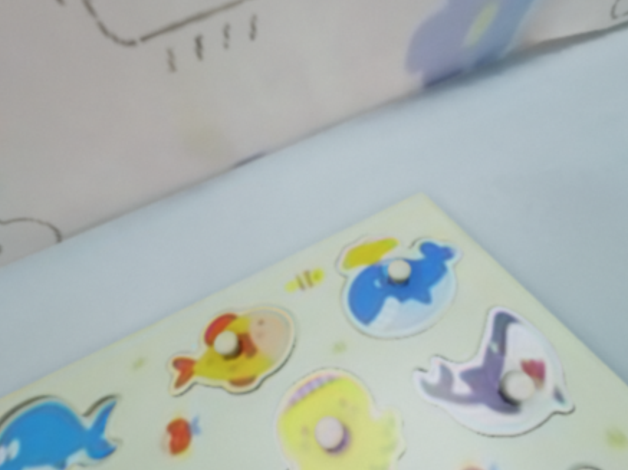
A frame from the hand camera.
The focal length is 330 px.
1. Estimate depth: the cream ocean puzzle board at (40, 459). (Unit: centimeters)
15.8
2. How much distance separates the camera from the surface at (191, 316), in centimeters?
19.1
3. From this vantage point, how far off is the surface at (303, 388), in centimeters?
15.0
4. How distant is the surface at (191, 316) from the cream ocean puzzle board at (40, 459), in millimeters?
94
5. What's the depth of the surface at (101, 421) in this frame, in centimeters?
16.4
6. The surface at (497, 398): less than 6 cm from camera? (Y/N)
N
